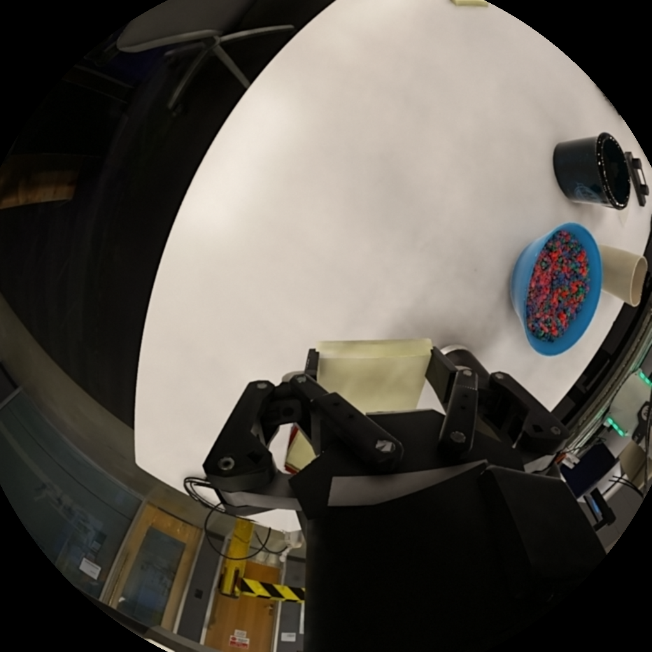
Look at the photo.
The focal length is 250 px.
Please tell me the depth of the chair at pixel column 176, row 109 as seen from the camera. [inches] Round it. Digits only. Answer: 27
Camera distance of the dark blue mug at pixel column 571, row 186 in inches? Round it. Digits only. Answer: 7
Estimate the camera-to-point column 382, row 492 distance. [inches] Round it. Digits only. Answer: 2
